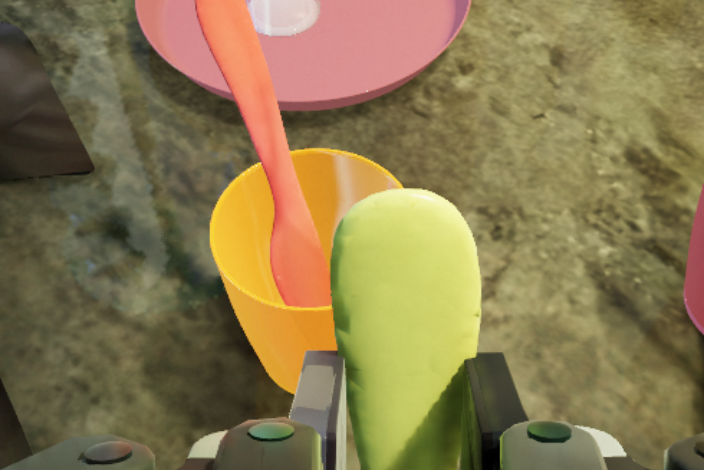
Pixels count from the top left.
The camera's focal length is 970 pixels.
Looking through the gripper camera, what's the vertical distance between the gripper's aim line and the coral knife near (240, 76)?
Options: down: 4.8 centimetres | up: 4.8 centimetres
up: 4.8 centimetres
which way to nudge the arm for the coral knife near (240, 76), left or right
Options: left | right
left
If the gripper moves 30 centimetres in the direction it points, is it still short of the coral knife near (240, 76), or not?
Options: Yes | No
No
